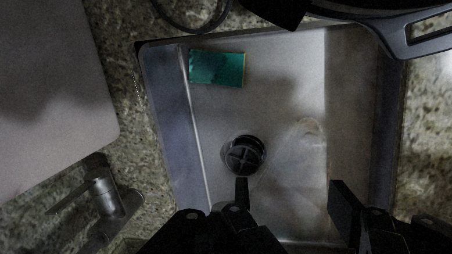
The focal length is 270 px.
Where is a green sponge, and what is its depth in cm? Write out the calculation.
Location: (223, 62)
Endpoints: (188, 65), (244, 70)
Apparent span = √((244 - 188)² + (70 - 65)²) = 56 px
Real span ≈ 11.4 cm
Depth = focal length × real span / apparent span = 270 × 11.4 / 56 = 55.0 cm
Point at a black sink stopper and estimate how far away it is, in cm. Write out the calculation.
Location: (239, 158)
Endpoints: (224, 159), (262, 159)
Apparent span = 262 - 224 = 38 px
Real span ≈ 8.5 cm
Depth = focal length × real span / apparent span = 270 × 8.5 / 38 = 60.4 cm
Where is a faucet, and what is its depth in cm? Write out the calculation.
Location: (117, 208)
Endpoints: (90, 195), (125, 224)
Apparent span = √((125 - 90)² + (224 - 195)²) = 45 px
Real span ≈ 7.8 cm
Depth = focal length × real span / apparent span = 270 × 7.8 / 45 = 46.8 cm
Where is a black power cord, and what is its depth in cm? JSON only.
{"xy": [160, 12], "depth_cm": 36.6}
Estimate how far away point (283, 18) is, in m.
0.157
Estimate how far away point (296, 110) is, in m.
0.550
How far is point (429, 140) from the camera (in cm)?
37.1
